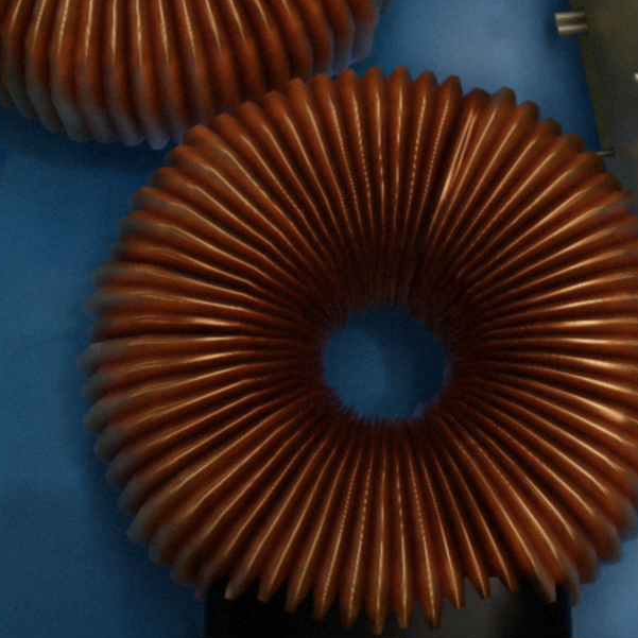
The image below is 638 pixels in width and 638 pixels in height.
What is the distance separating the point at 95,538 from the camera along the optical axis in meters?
0.13

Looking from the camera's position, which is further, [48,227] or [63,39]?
[48,227]

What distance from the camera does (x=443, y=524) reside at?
0.345 feet

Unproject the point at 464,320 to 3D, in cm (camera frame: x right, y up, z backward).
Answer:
(1.3, 0.0, -11.5)

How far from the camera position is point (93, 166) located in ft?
0.46

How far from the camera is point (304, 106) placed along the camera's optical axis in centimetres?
11.4

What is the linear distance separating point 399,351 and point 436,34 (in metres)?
0.04

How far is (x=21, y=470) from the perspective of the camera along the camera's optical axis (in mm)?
134

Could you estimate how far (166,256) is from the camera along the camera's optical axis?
0.363 feet

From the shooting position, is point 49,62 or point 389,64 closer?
point 49,62

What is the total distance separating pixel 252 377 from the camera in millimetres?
109

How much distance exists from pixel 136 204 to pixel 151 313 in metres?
0.01

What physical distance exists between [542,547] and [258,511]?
0.93 inches

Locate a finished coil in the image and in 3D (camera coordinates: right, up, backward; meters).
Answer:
[551, 386], at (0.020, -0.006, -0.108)

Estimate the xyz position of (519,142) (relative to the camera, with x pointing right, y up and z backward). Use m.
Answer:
(0.018, 0.016, -0.114)

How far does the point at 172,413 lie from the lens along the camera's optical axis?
4.24 inches

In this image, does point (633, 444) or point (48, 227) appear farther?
point (48, 227)

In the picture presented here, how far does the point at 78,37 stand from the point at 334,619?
0.06 metres
